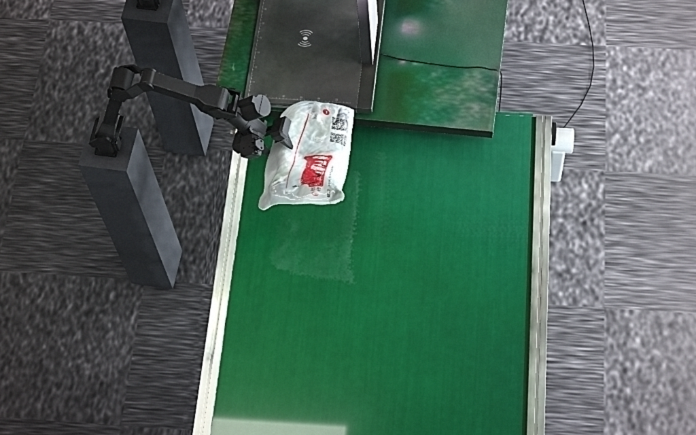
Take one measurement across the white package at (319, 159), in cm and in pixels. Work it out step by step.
Real size ≈ 21.4 cm
Edge pixels: (269, 153), (348, 163)
Size in the image = √((348 − 269)² + (163 − 153)²) = 80 px
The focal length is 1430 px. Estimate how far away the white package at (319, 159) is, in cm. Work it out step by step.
Distance = focal length × real size / size in the image = 1430 × 21.4 / 80 = 382.5 cm
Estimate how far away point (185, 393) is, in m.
4.528
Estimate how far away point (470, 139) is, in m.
4.066
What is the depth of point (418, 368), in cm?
375.2
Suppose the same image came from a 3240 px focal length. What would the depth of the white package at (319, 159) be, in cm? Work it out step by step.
Distance = focal length × real size / size in the image = 3240 × 21.4 / 80 = 866.7 cm
